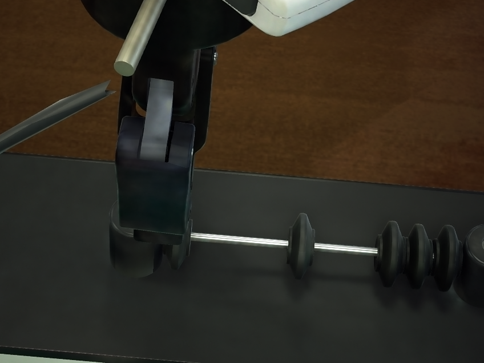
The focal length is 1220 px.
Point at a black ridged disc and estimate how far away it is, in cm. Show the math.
Pixel: (446, 269)
Endpoints: (445, 291), (448, 224)
Apparent size = sqrt((448 - 445)^2 + (291 - 224)^2) = 67 px
Actual size: about 3.1 cm
Depth = focal length * actual size / apparent size = 1220 * 3.1 / 67 = 56.4 cm
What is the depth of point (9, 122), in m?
1.77
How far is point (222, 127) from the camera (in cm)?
178.0
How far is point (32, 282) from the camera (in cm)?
57.8
